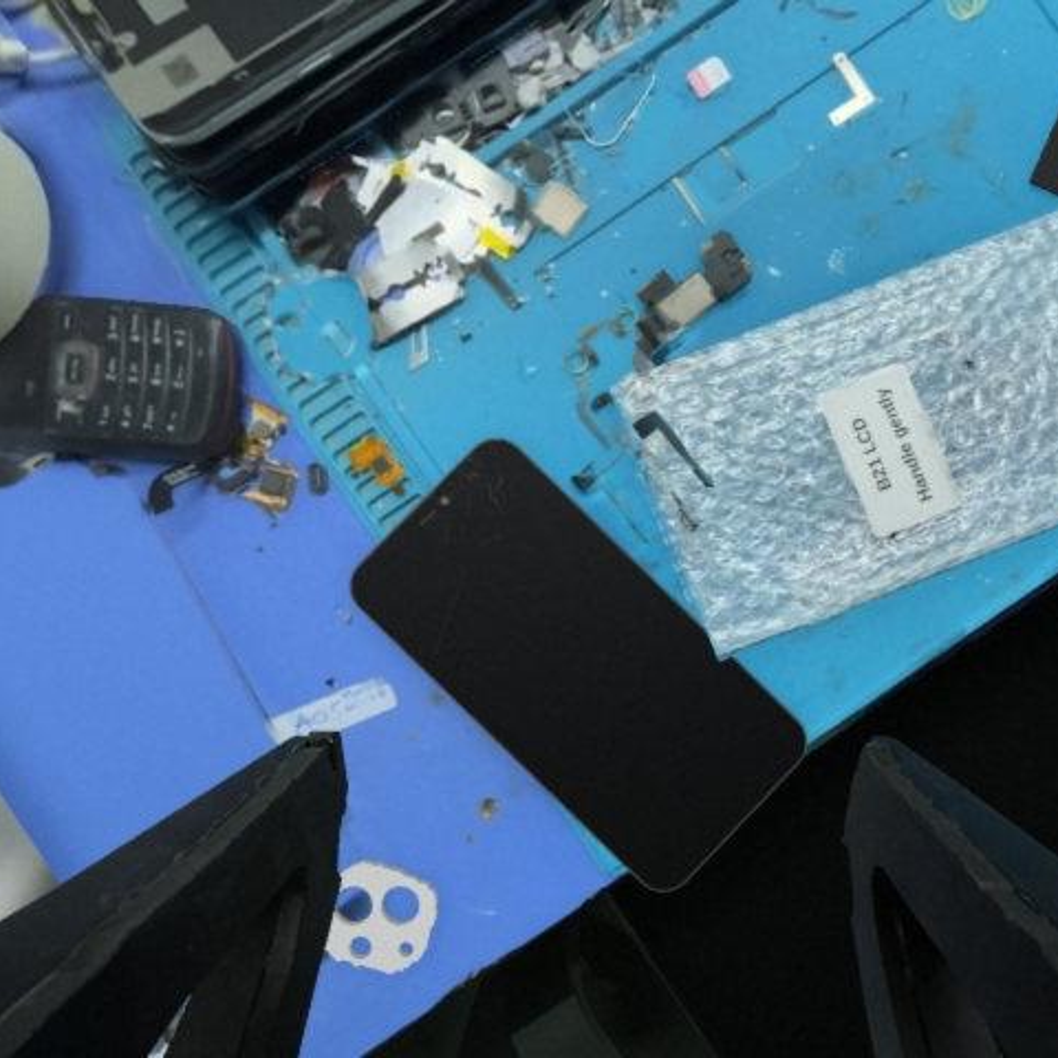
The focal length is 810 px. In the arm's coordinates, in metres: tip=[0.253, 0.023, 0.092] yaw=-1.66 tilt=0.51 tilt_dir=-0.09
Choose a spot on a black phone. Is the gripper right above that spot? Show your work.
Black phone: at (492, 9)
Going straight down, the gripper lands at: (611, 624)
Gap right in the picture ≈ -0.037 m
Gap up in the picture ≈ 0.182 m
Picture right, in the arm's axes = (cos(yaw), sin(yaw)) = (cos(-1.66), sin(-1.66)) = (-0.089, -0.996)
Picture up, in the arm's axes = (-sin(yaw), cos(yaw)) = (0.996, -0.089)
Move = gap right * picture right + gap up * picture up = -0.037 * (-0.089, -0.996) + 0.182 * (0.996, -0.089) = (0.185, 0.021) m
New position = tip + move = (0.253, 0.023) + (0.185, 0.021) = (0.438, 0.044) m
Distance to move = sqrt(0.185^2 + 0.021^2) = 0.186 m
Lined up (within 0.02 m)? 0.186 >= 0.02, so no
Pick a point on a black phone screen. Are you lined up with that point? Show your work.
Black phone screen: at (494, 611)
Going straight down, the gripper lands at: (611, 624)
Gap right in the picture ≈ -0.036 m
Gap up in the picture ≈ 0.004 m
Picture right, in the arm's axes = (cos(yaw), sin(yaw)) = (cos(-1.66), sin(-1.66)) = (-0.089, -0.996)
Picture up, in the arm's axes = (-sin(yaw), cos(yaw)) = (0.996, -0.089)
Move = gap right * picture right + gap up * picture up = -0.036 * (-0.089, -0.996) + 0.004 * (0.996, -0.089) = (0.007, 0.035) m
New position = tip + move = (0.253, 0.023) + (0.007, 0.035) = (0.260, 0.058) m
Distance to move = sqrt(0.007^2 + 0.035^2) = 0.036 m
Lined up (within 0.02 m)? 0.036 >= 0.02, so no
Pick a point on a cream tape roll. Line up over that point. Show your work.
Cream tape roll: at (1, 247)
Going straight down, the gripper lands at: (611, 624)
Gap right in the picture ≈ -0.177 m
Gap up in the picture ≈ 0.109 m
Picture right, in the arm's axes = (cos(yaw), sin(yaw)) = (cos(-1.66), sin(-1.66)) = (-0.089, -0.996)
Picture up, in the arm's axes = (-sin(yaw), cos(yaw)) = (0.996, -0.089)
Move = gap right * picture right + gap up * picture up = -0.177 * (-0.089, -0.996) + 0.109 * (0.996, -0.089) = (0.124, 0.167) m
New position = tip + move = (0.253, 0.023) + (0.124, 0.167) = (0.377, 0.190) m
Distance to move = sqrt(0.124^2 + 0.167^2) = 0.208 m
Lined up already (within 0.02 m)? 0.208 >= 0.02, so no
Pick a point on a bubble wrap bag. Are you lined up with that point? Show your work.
Bubble wrap bag: at (821, 424)
Going straight down, the gripper lands at: (611, 624)
Gap right in the picture ≈ 0.065 m
Gap up in the picture ≈ 0.065 m
Picture right, in the arm's axes = (cos(yaw), sin(yaw)) = (cos(-1.66), sin(-1.66)) = (-0.089, -0.996)
Picture up, in the arm's axes = (-sin(yaw), cos(yaw)) = (0.996, -0.089)
Move = gap right * picture right + gap up * picture up = 0.065 * (-0.089, -0.996) + 0.065 * (0.996, -0.089) = (0.059, -0.071) m
New position = tip + move = (0.253, 0.023) + (0.059, -0.071) = (0.312, -0.048) m
Distance to move = sqrt(0.059^2 + (-0.071)^2) = 0.092 m
Lined up (within 0.02 m)? 0.092 >= 0.02, so no
